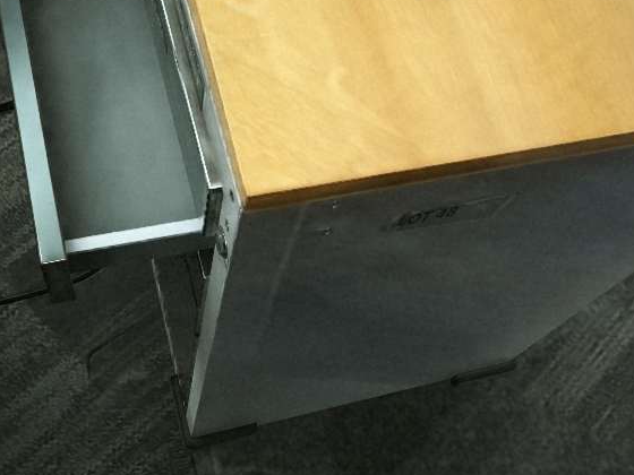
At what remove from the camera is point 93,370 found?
4.197 ft

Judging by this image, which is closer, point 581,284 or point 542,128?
point 542,128

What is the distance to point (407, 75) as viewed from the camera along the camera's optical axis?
1.670ft

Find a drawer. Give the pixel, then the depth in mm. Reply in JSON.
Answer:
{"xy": [164, 25], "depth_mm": 567}

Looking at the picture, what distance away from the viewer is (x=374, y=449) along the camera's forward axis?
4.283 feet

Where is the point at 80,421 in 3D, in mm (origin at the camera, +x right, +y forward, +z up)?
(-346, 1246, -270)

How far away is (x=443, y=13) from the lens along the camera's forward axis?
1.751 feet

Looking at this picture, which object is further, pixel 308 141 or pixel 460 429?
pixel 460 429

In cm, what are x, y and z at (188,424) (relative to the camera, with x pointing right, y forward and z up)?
(-16.3, 107.8, -23.8)

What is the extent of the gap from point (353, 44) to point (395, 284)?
24.2cm

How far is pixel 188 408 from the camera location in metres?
1.036

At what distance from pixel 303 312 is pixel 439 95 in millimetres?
253

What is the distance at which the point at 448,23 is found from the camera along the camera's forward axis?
531mm

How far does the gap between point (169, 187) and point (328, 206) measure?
21.8 cm

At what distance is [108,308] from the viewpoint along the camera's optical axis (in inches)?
52.04

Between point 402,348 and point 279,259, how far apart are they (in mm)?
400

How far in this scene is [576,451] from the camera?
136.2 centimetres

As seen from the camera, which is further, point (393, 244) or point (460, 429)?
point (460, 429)
